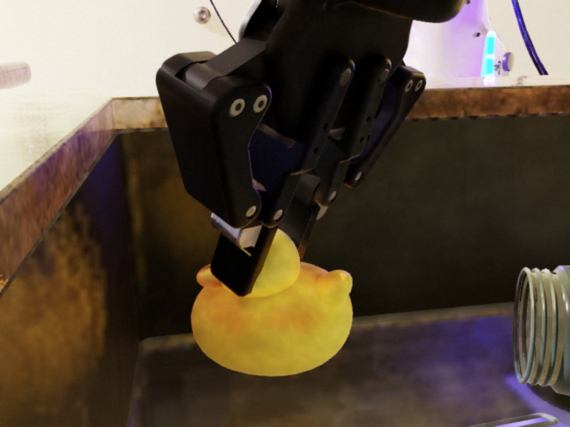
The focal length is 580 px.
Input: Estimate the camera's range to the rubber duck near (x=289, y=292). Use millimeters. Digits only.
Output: 246
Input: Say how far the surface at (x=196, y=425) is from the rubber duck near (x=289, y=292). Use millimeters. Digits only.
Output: 95
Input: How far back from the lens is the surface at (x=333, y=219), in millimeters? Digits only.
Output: 358
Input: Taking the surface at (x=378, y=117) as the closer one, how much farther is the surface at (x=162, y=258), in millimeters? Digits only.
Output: 94
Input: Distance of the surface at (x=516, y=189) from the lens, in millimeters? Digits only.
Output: 372
